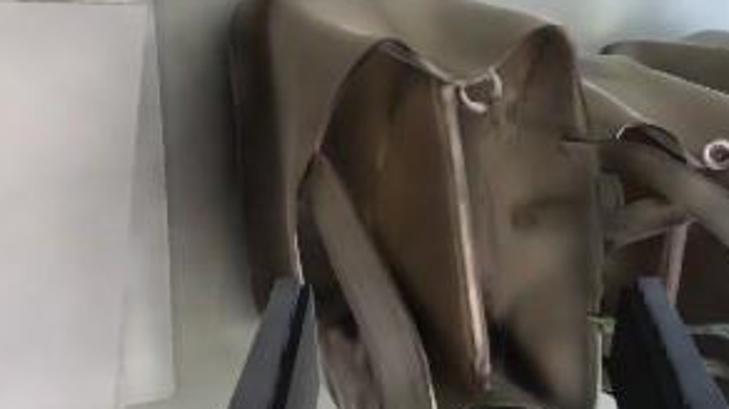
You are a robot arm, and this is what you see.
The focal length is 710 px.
1. how far point 268,158 from point 413,360
(a) 14.3 cm (b) 25.7 cm
(b) 25.7 cm
2. how far point 158,367 from point 540,108
(a) 15.6 cm (b) 31.7 cm (c) 3.8 cm (d) 7.7 cm
(b) 31.7 cm
3. how far point 363,362 from point 41,46
(a) 13.2 cm (b) 58.3 cm (c) 27.7 cm
(c) 27.7 cm
4. Guess how far point 530,320 is from the lens.
(a) 102.0 cm (b) 46.4 cm
(b) 46.4 cm
5. Tell me the distance from the viewpoint to point 540,108.
(a) 18.3 cm (b) 39.2 cm (c) 26.8 cm (d) 57.5 cm
(b) 39.2 cm
